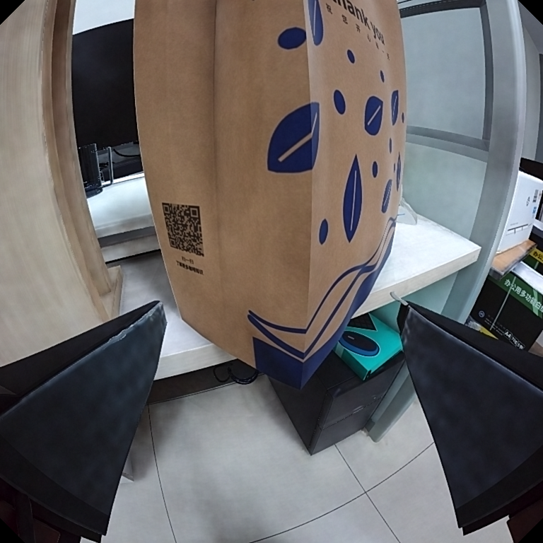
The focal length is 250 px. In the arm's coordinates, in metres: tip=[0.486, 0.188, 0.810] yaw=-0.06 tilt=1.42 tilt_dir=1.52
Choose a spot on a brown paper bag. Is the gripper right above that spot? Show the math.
Brown paper bag: pixel (289, 269)
Going straight down, the gripper lands at: (277, 508)
Error right in the image ~ 0.003 m
Error up in the image ~ 0.024 m
Image right, in the arm's axes = (cos(yaw), sin(yaw)) = (cos(-0.06), sin(-0.06)) = (0.998, -0.060)
Image up, in the arm's axes = (-sin(yaw), cos(yaw)) = (0.060, 0.998)
Move = error right * image right + error up * image up = 0.003 * (0.998, -0.060) + 0.024 * (0.060, 0.998) = (0.004, 0.024) m
Target = tip + move = (0.486, 0.188) + (0.004, 0.024) = (0.490, 0.212) m
Distance to move = sqrt(0.004**2 + 0.024**2) = 0.024 m
Lined up (within 0.02 m)? 0.024 >= 0.02, so no
